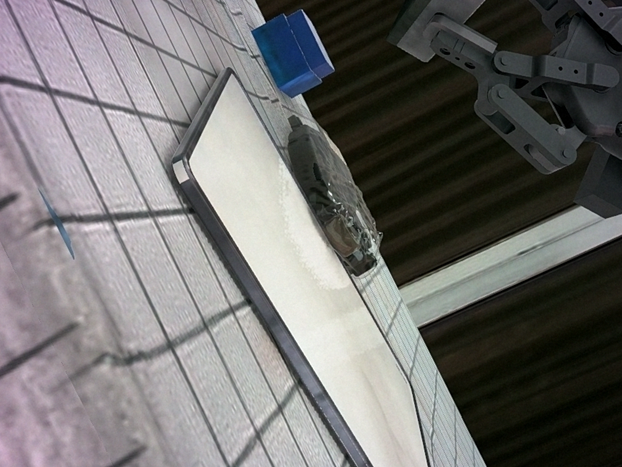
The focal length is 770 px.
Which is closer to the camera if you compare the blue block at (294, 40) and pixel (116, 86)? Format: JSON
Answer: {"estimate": "pixel (116, 86)"}
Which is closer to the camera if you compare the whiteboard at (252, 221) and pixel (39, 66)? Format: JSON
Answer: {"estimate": "pixel (39, 66)"}
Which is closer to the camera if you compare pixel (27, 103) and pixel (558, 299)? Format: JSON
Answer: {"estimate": "pixel (27, 103)"}
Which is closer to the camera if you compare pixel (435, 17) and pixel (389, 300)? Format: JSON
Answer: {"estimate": "pixel (435, 17)"}
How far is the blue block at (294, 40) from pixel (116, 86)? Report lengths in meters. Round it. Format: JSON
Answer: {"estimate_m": 0.44}
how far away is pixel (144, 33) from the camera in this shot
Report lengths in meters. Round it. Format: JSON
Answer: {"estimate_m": 0.40}
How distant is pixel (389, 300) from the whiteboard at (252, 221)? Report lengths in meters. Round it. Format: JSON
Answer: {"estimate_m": 0.44}
